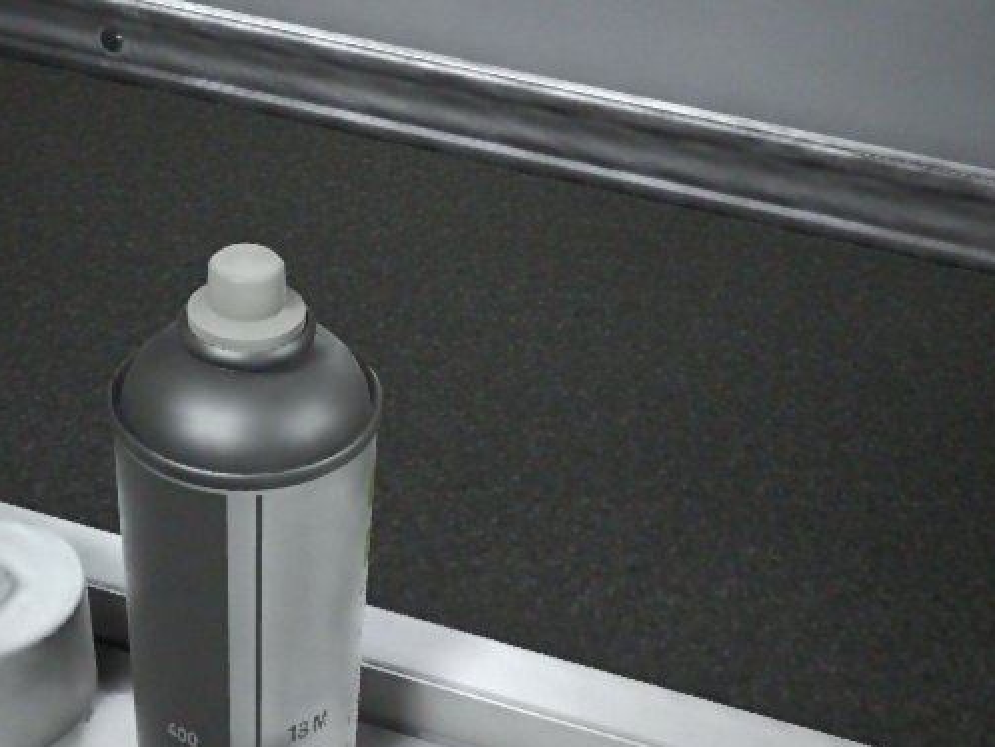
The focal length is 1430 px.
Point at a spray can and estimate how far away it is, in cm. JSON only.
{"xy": [202, 436], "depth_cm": 32.7}
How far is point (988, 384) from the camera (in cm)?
187.3
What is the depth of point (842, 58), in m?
0.299
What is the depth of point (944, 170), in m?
0.301
